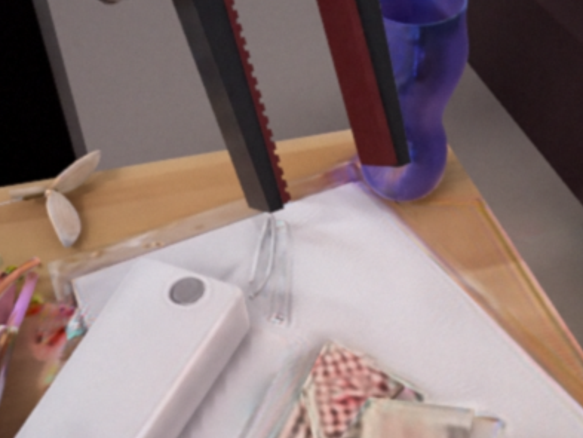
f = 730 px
Input: Give the depth of the beige card at column 393, row 426 relative to the camera.
1. 75.3 cm
2. 52.9 cm
3. 37.1 cm
4. 107.3 cm
Output: 3
Input: Which object lies further away from the lens, the spot at column 411, row 250 or the spot at column 160, row 337?
1. the spot at column 160, row 337
2. the spot at column 411, row 250
Output: 2
Input: Give the depth of the spot at column 187, row 248 relative to the camera.
1. 73.2 cm
2. 48.1 cm
Output: 2
Input: Determine the distance from the beige card at column 393, row 426 to the spot at column 131, row 371.
1. 55.2 cm
2. 6.7 cm
3. 27.4 cm
4. 13.6 cm
Output: 4
Input: Distance of the spot at column 131, row 371 from the lens?
1. 22.8 cm
2. 37.5 cm
Output: 2
Input: Tell me the distance from the viewpoint to the spot at column 6, row 276.
1. 191.2 cm
2. 69.0 cm
3. 41.5 cm
4. 114.9 cm
Output: 3
Input: How far does the spot at column 316, row 187 lie from the point of view of this shot?
1. 105.2 cm
2. 52.6 cm
Output: 2
